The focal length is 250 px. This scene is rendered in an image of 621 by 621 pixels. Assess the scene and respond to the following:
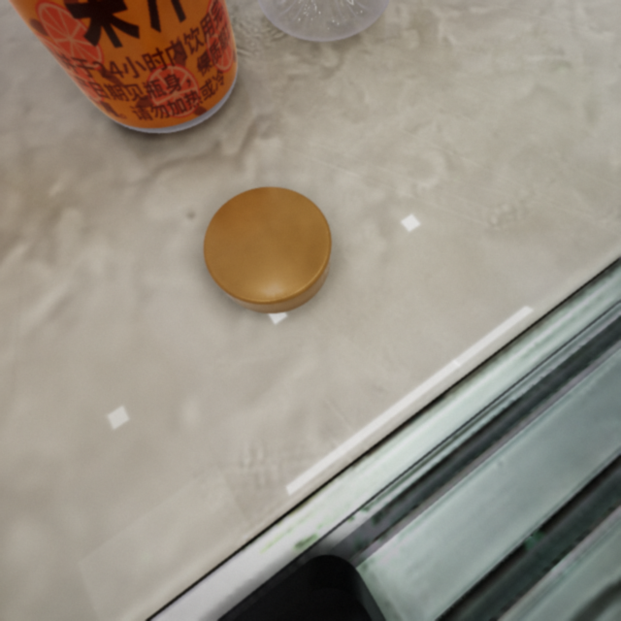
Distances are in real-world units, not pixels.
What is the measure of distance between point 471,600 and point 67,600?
0.361 feet

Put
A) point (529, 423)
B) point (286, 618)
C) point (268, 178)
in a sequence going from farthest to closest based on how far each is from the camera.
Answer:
point (268, 178) → point (529, 423) → point (286, 618)

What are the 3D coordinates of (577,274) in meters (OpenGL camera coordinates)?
(0.090, 0.012, -0.082)

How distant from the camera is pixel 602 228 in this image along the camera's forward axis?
3.39 inches

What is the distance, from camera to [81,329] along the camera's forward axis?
0.082 meters

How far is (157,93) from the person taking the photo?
0.082 metres

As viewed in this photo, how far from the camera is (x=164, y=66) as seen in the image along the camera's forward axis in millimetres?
76

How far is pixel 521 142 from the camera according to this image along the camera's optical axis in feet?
0.314

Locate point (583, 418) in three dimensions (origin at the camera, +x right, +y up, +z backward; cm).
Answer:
(8.1, -3.2, -7.3)

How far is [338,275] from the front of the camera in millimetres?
84

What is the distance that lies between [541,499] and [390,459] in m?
0.042

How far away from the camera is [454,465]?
0.077 m

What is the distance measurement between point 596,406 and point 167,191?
0.160 meters

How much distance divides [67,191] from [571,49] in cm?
21.8

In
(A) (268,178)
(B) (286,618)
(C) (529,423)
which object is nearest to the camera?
(B) (286,618)

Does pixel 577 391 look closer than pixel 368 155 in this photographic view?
Yes

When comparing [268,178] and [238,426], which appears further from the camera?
[268,178]

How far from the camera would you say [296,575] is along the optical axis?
0.061 m

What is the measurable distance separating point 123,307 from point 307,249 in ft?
0.215

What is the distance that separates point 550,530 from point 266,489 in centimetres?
8.5

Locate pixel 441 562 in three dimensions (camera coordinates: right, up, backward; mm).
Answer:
(35, -67, -65)

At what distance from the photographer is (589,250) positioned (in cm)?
8.4

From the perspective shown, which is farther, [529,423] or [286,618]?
[529,423]
